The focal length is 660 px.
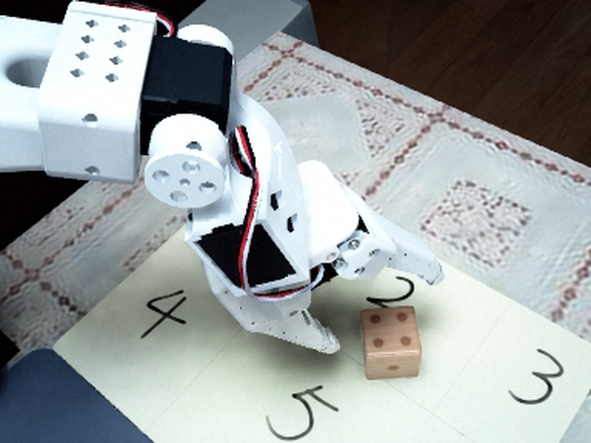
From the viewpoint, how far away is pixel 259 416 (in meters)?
0.36

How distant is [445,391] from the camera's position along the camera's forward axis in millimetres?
358

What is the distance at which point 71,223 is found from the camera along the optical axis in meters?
0.46

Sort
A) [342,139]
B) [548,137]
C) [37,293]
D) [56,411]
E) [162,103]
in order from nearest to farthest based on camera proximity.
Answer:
[162,103], [56,411], [37,293], [342,139], [548,137]

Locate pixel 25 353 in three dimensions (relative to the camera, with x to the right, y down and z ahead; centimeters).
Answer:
(-16.3, 8.0, 40.0)

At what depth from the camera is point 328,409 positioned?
14.08 inches

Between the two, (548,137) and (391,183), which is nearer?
(391,183)

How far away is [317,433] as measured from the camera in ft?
1.15

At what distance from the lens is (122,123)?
191mm

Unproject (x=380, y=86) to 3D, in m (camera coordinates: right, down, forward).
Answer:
(0.066, -0.105, 0.518)

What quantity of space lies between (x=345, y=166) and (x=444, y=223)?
82 millimetres

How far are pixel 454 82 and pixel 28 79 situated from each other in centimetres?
151.2

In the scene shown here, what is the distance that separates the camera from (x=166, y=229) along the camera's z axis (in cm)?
44.9

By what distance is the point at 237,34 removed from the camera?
1331 millimetres

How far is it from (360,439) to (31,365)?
0.647ft

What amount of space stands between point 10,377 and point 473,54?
1.52 meters

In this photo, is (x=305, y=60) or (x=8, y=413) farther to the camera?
(x=305, y=60)

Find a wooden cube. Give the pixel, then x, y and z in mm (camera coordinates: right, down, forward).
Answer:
(391, 349), at (50, 66, 343)
